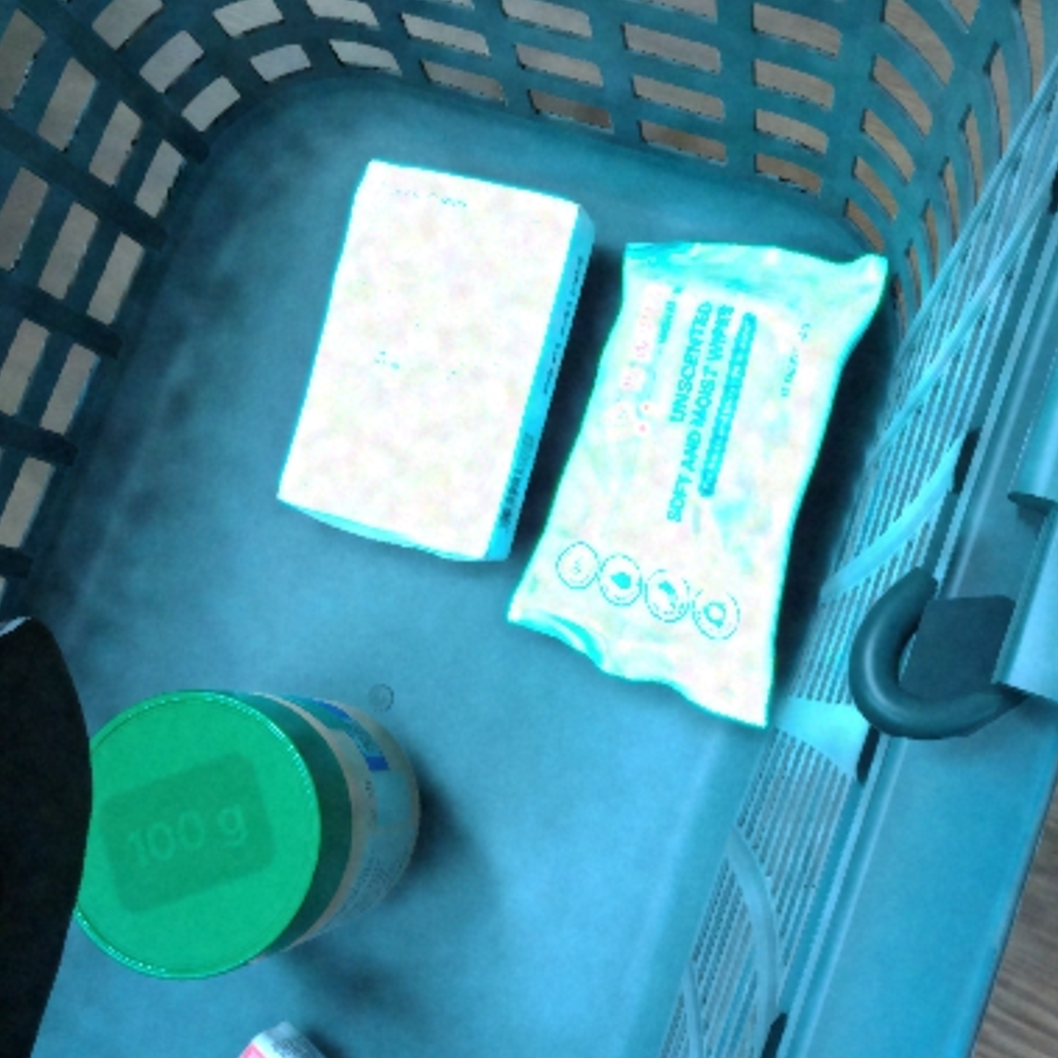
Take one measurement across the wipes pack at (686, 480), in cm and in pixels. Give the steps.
True span ≈ 12.6 cm
Edges: (633, 677), (751, 246)
Span in pixels = √((751 - 633)² + (677 - 246)²) = 447 px
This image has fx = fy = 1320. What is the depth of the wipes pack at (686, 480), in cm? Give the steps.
Depth = focal length × true span / span in pixels = 1320 × 12.6 / 447 = 37.2 cm
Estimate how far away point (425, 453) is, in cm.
37.7
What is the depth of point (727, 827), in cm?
36.6
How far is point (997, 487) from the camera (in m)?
0.138
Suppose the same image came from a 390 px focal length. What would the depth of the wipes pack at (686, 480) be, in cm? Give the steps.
Depth = focal length × true span / span in pixels = 390 × 12.6 / 447 = 11.0 cm
